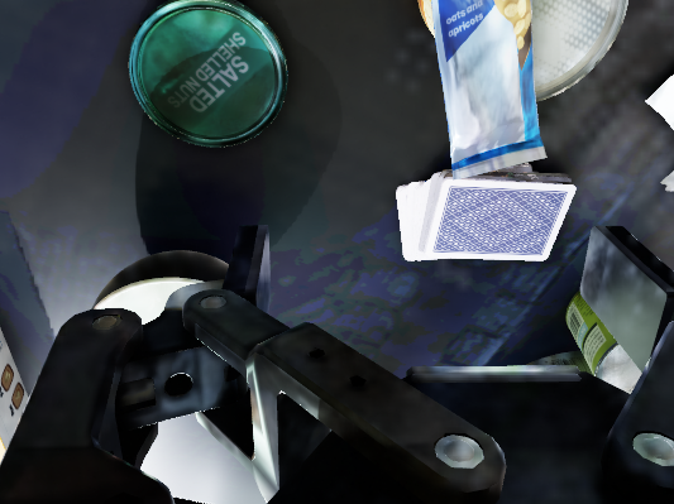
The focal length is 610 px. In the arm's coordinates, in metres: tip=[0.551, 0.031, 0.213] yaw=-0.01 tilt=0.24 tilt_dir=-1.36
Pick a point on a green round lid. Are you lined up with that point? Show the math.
Green round lid: pixel (191, 47)
Going straight down, the gripper lands at: (351, 13)
Gap right in the image ≈ -0.086 m
Gap up in the image ≈ -0.015 m
Image right, in the arm's axes = (cos(yaw), sin(yaw)) = (cos(-0.01), sin(-0.01)) = (1.000, -0.010)
Image up, in the arm's axes = (-sin(yaw), cos(yaw)) = (0.010, 1.000)
Move = gap right × image right + gap up × image up = -0.086 × (1.000, -0.010) + (-0.015) × (0.010, 1.000) = (-0.086, -0.014) m
New position = tip + move = (0.551, 0.031) + (-0.086, -0.014) = (0.465, 0.017) m
Length of the move = √((-0.086)² + (-0.014)²) = 0.087 m
Lined up (within 0.02 m)? 0.087 ≥ 0.02, so no
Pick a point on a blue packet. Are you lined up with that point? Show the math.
Blue packet: pixel (493, 49)
Going straight down, the gripper lands at: (351, 13)
Gap right in the image ≈ 0.055 m
Gap up in the image ≈ 0.009 m (measured parallel to the ground, though from here the point appears below the landing spot)
Image right, in the arm's axes = (cos(yaw), sin(yaw)) = (cos(-0.01), sin(-0.01)) = (1.000, -0.010)
Image up, in the arm's axes = (-sin(yaw), cos(yaw)) = (0.010, 1.000)
Move = gap right × image right + gap up × image up = 0.055 × (1.000, -0.010) + 0.009 × (0.010, 1.000) = (0.055, 0.008) m
New position = tip + move = (0.551, 0.031) + (0.055, 0.008) = (0.606, 0.039) m
Length of the move = √(0.055² + 0.008²) = 0.056 m
Lined up (within 0.02 m)? 0.056 ≥ 0.02, so no
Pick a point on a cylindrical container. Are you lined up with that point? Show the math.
Cylindrical container: pixel (607, 29)
Going straight down, the gripper lands at: (351, 13)
Gap right in the image ≈ 0.114 m
Gap up in the image ≈ 0.011 m (measured parallel to the ground, though from here the point appears below the landing spot)
Image right, in the arm's axes = (cos(yaw), sin(yaw)) = (cos(-0.01), sin(-0.01)) = (1.000, -0.010)
Image up, in the arm's axes = (-sin(yaw), cos(yaw)) = (0.010, 1.000)
Move = gap right × image right + gap up × image up = 0.114 × (1.000, -0.010) + 0.011 × (0.010, 1.000) = (0.114, 0.010) m
New position = tip + move = (0.551, 0.031) + (0.114, 0.010) = (0.665, 0.041) m
Length of the move = √(0.114² + 0.010²) = 0.114 m
Lined up (within 0.02 m)? 0.114 ≥ 0.02, so no
